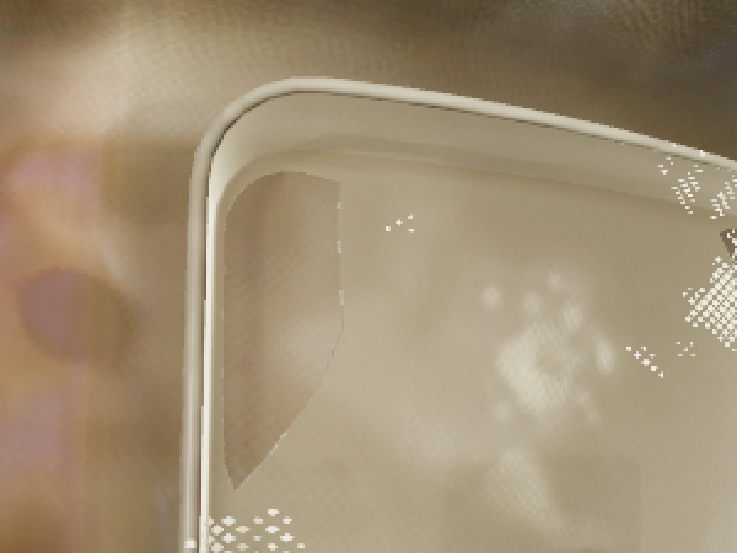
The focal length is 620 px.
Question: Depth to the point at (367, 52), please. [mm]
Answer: 140

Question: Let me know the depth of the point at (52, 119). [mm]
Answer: 120

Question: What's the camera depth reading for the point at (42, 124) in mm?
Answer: 119

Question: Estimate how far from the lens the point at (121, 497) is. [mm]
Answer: 104

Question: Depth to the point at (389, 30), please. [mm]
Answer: 138

